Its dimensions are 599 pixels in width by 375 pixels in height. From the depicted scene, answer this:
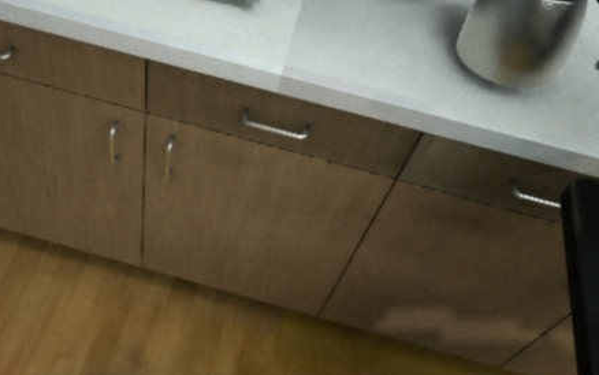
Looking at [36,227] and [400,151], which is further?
[36,227]

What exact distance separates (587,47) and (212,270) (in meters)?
0.852

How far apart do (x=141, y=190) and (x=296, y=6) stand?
48.8 centimetres

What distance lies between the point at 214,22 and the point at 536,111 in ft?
1.571

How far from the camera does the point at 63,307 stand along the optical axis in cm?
148.4

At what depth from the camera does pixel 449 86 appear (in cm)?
93.7

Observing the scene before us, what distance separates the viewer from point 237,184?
115.4 centimetres

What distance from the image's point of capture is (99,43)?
0.890 meters

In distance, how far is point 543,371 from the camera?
59.49 inches

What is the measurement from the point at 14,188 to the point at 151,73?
54.0 centimetres

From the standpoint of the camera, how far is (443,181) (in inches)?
41.45

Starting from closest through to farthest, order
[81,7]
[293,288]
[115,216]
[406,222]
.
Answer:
[81,7]
[406,222]
[115,216]
[293,288]

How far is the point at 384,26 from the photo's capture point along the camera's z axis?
0.988 metres

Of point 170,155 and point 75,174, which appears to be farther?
point 75,174

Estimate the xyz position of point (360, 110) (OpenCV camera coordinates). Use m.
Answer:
(0.085, -0.110, 0.913)

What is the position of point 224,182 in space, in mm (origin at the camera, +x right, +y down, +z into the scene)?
(-138, -9, 1158)

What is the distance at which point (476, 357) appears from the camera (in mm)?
1521
